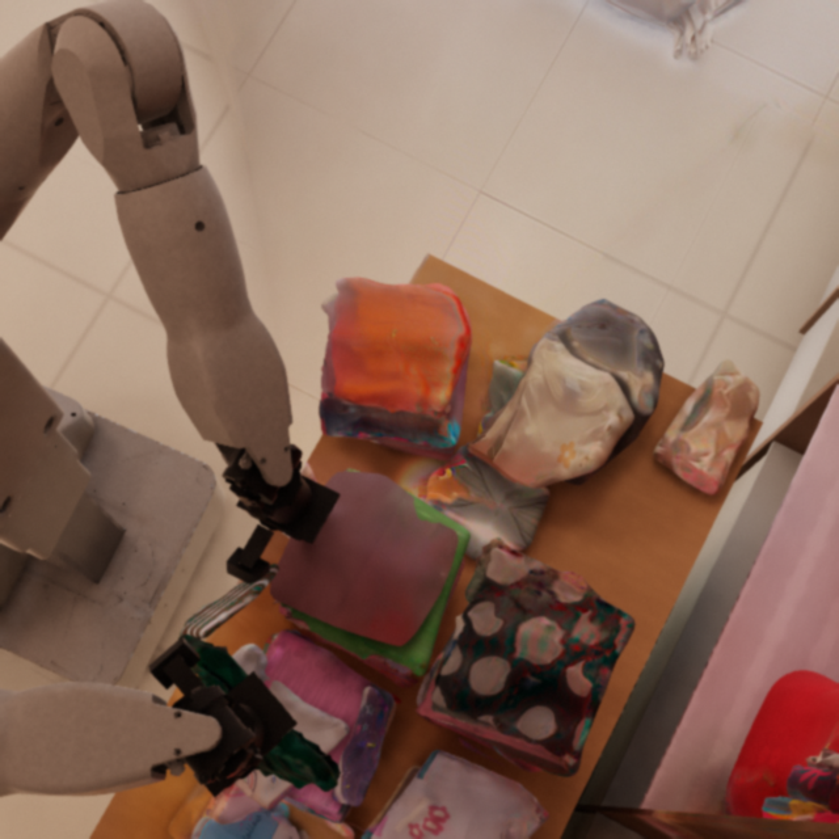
Question: Longest side of the beige-pink outfit — how long? Give it in metres.
Answer: Somewhere around 0.19 metres.

Question: Can you estimate how wide the beige-pink outfit actually is? Give it in metres.
Answer: About 0.11 metres across.

Question: is the orange shirt at (379, 336) over 0.08 metres wide
(yes/no)
Answer: yes

